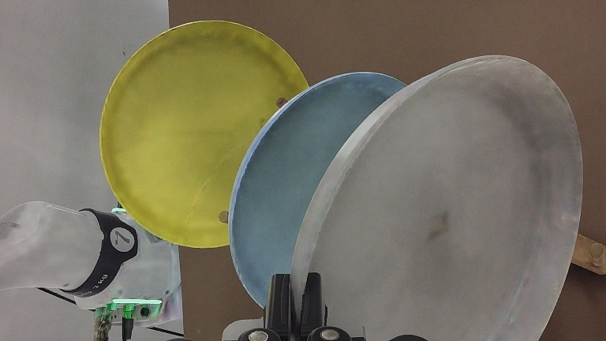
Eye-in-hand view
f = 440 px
Seen from the camera, the spot at pixel [560, 196] lies at a depth of 244 mm.
Of the spot at pixel [50, 94] and the spot at pixel [559, 9], the one sitting further away is the spot at pixel [50, 94].
The spot at pixel [541, 115] sits 219 mm from the camera.
When the spot at pixel [215, 228] and the spot at pixel [39, 217] are compared by camera distance, the farther is the spot at pixel [39, 217].
The spot at pixel [485, 132] lies at roughly 208 mm from the camera.
The distance from the spot at pixel [50, 94] to the spot at pixel [541, 115] is 1190 mm.
